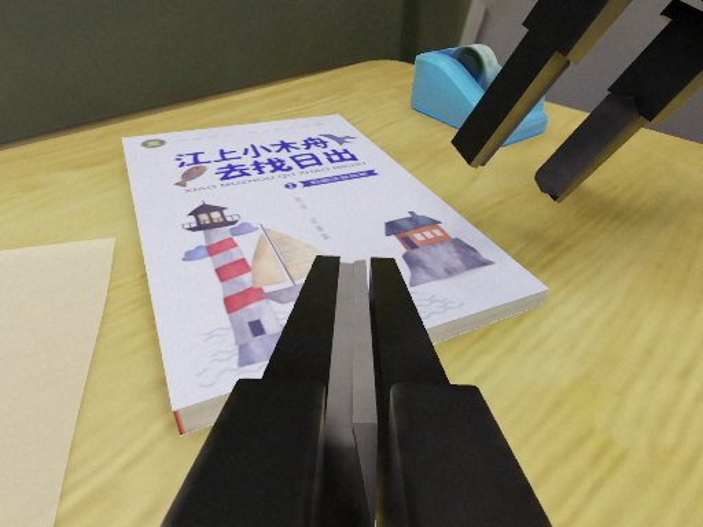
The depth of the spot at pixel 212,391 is 13.6 centimeters.
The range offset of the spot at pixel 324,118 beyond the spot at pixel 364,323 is 27.0 centimeters.
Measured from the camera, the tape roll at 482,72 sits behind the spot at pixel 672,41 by 15.4 centimeters.
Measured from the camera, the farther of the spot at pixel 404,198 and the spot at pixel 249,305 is the spot at pixel 404,198.
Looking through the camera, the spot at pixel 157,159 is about 25.7 centimeters away.
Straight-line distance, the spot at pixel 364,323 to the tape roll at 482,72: 31.6 centimeters.
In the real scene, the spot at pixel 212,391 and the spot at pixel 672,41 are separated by 20.0 centimeters, point to point.
